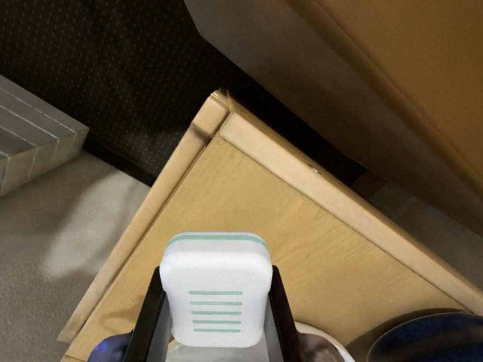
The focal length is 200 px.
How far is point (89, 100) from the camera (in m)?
0.804
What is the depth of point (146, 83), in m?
0.777
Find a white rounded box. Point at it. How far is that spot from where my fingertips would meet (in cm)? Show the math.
Where the fingertips would meet: pixel (217, 275), depth ≈ 9.6 cm
White rounded box: pixel (229, 290), depth ≈ 7.5 cm
Ahead = object depth - fingertip depth = 7.5 - 9.6 = -2.1 cm
Right of the fingertips ≈ 0.5 cm
Down from the fingertips ≈ -0.4 cm
Straight-line distance = √(ahead² + right² + down²) = √((-2.1)² + 0.5² + (-0.4)²) = 2.2 cm
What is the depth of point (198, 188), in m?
0.161
